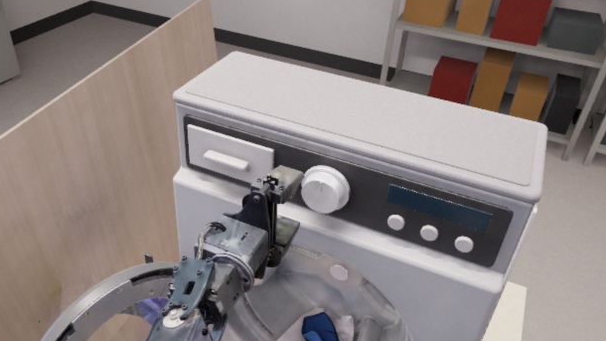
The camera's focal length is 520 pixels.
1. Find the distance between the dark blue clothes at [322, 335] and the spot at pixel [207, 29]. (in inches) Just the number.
45.7
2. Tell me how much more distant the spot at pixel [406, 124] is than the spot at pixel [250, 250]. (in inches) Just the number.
4.3
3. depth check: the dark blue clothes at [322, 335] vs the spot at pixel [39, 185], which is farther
spot at pixel [39, 185]
